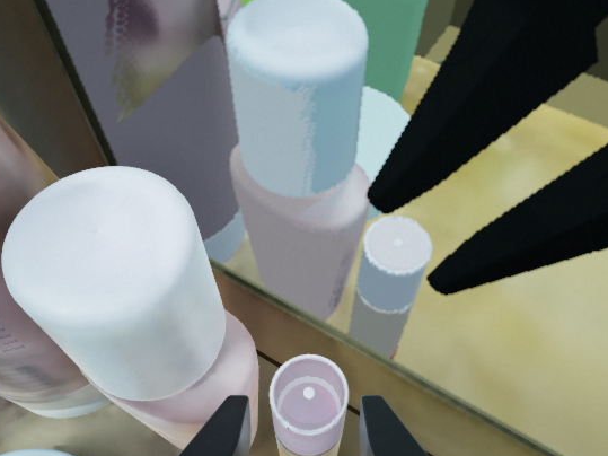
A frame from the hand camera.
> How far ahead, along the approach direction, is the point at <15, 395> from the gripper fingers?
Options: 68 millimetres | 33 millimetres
33 millimetres
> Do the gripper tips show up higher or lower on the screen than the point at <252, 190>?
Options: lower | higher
lower
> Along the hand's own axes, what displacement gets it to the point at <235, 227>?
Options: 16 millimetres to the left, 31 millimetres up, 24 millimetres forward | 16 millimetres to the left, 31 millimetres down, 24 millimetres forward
16 millimetres to the left, 31 millimetres up, 24 millimetres forward
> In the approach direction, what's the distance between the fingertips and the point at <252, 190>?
11 millimetres
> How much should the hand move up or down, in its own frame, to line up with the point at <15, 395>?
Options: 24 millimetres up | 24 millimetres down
24 millimetres down
